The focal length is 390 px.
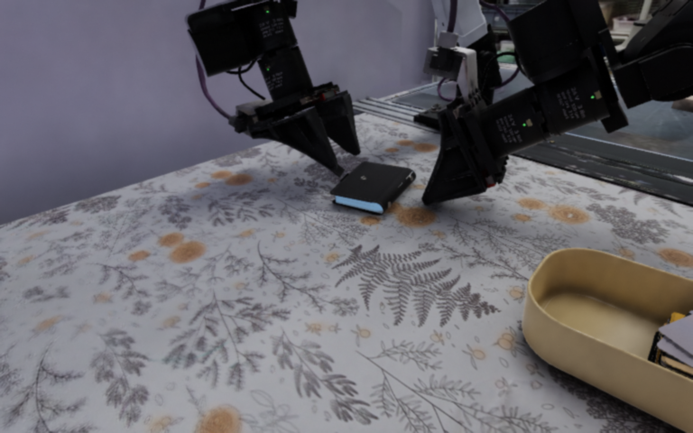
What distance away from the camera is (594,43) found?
33.8 cm

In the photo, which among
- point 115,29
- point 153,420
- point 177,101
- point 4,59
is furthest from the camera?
point 177,101

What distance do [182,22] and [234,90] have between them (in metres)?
0.137

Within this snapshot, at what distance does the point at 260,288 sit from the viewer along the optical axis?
1.235 feet

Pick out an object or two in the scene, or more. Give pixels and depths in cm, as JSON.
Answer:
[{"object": "black card holder", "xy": [372, 179], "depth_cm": 51.5}]

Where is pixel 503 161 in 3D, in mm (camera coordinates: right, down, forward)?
(175, -62, 434)

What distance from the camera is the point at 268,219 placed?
48.6cm

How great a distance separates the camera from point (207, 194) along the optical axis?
557 mm

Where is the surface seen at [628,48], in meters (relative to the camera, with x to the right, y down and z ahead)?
(0.258, -0.154, 0.357)

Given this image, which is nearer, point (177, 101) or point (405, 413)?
point (405, 413)

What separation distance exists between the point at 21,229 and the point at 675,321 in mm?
690

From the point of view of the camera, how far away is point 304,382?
0.285 metres

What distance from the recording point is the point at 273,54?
0.482 m

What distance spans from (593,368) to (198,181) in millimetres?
537

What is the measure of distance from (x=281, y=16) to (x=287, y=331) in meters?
0.367

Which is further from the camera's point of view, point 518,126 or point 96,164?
point 96,164

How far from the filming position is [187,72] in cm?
66.6

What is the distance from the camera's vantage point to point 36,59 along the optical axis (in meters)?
0.540
